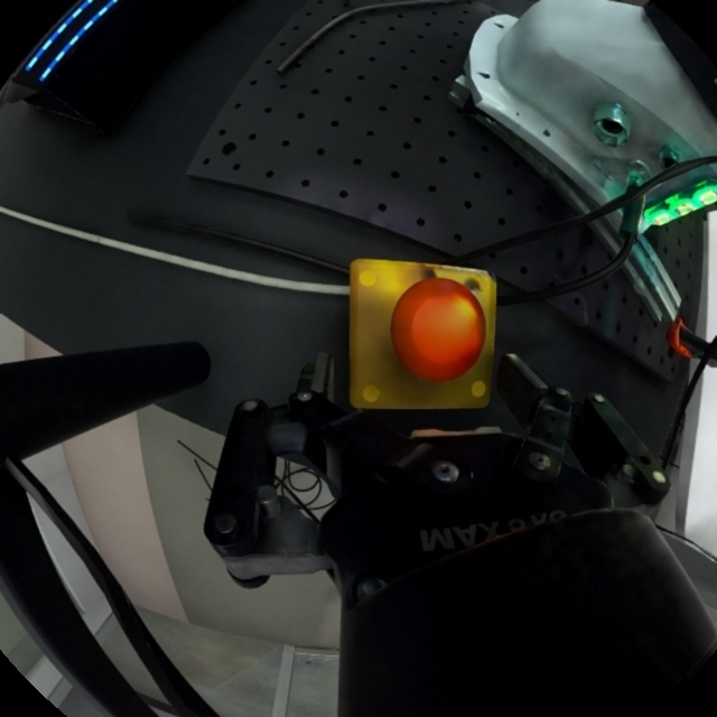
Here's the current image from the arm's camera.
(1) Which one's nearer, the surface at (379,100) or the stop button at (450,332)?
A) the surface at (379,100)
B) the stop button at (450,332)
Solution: B) the stop button at (450,332)
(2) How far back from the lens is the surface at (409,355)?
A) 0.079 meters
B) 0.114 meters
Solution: B) 0.114 meters
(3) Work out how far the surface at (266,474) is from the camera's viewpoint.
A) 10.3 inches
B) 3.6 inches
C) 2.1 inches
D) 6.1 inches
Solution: B) 3.6 inches
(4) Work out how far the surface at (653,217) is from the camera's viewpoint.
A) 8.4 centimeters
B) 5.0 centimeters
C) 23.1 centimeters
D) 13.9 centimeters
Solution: D) 13.9 centimeters
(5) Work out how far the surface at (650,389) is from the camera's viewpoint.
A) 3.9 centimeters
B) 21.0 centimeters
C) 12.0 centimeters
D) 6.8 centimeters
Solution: B) 21.0 centimeters
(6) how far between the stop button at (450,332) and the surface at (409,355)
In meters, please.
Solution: 0.017 meters
